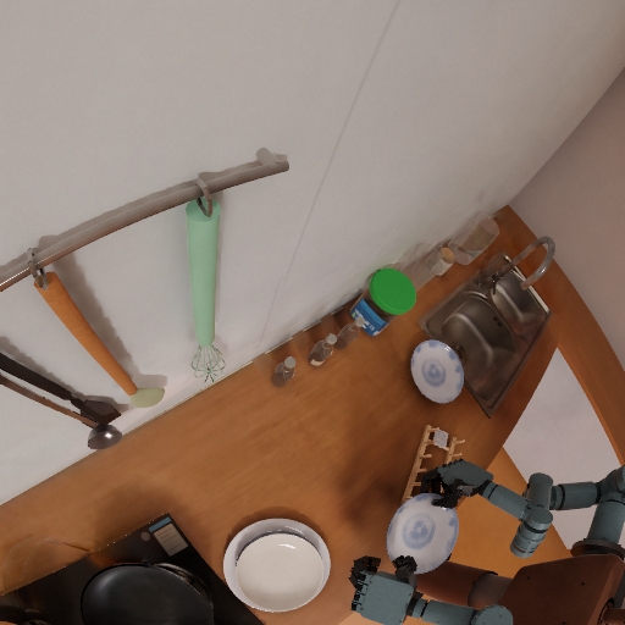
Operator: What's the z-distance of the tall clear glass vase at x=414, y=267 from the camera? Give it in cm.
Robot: 89.7 cm.
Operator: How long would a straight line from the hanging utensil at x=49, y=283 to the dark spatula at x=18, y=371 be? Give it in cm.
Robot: 14.0 cm.
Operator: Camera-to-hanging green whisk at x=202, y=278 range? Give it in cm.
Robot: 29.3 cm.
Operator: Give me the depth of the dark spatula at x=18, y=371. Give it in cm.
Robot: 21.9 cm.
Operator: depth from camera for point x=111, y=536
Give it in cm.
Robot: 52.5 cm.
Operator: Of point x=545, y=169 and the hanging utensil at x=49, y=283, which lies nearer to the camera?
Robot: The hanging utensil at x=49, y=283.
